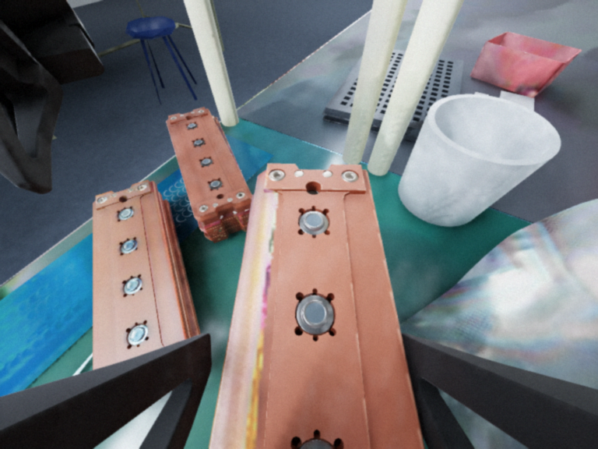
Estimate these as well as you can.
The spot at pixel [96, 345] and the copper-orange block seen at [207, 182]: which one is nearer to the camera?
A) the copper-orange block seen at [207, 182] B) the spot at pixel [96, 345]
B)
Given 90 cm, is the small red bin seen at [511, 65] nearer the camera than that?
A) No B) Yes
B)
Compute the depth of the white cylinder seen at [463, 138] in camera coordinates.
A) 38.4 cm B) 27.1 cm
B)
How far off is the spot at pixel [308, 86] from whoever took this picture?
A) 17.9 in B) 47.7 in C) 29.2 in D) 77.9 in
A)
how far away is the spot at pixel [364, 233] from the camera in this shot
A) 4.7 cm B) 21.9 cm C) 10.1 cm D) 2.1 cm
C)
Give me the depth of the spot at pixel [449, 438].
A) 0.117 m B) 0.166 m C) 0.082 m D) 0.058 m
D)
